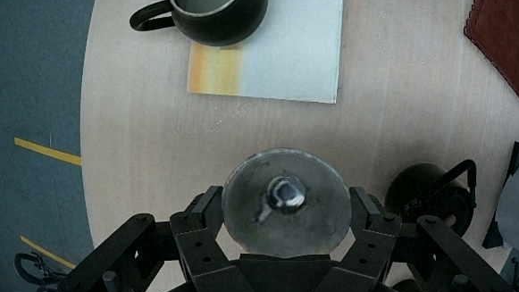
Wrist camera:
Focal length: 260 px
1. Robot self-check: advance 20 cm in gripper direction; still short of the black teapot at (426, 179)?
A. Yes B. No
B
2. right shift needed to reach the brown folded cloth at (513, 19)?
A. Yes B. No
A
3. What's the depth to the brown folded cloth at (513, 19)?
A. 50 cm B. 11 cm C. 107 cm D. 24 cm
D
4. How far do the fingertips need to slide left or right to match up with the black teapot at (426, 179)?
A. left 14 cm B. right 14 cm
B
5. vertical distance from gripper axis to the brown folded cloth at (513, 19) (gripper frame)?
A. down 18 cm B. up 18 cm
B
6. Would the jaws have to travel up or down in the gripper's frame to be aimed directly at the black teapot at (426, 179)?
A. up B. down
B
